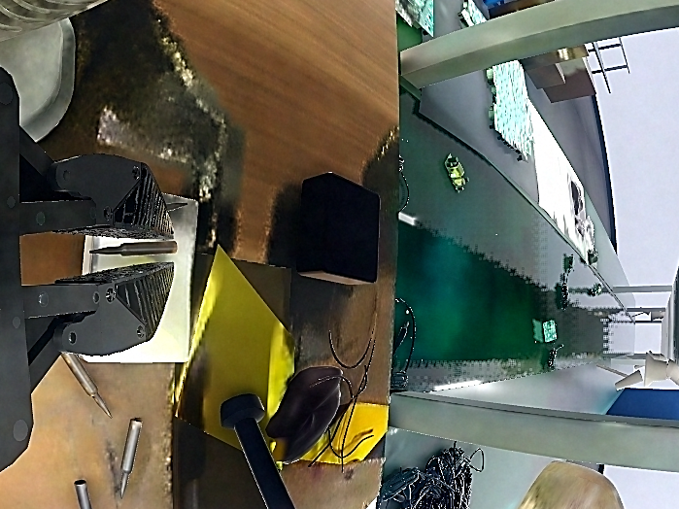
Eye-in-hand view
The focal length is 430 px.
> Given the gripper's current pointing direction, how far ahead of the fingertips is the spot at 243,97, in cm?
7.5 cm
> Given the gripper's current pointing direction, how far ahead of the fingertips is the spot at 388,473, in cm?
29.8 cm
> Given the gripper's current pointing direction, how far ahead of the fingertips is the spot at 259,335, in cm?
5.9 cm
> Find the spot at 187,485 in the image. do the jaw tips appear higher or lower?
higher
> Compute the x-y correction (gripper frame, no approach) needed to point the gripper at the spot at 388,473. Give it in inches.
5.5 in to the right, 11.3 in down
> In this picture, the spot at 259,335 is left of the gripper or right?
right
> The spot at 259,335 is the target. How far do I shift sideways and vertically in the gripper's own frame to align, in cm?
3.3 cm to the right, 5.3 cm down
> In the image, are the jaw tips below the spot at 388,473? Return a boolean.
false
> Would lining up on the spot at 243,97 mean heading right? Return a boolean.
true
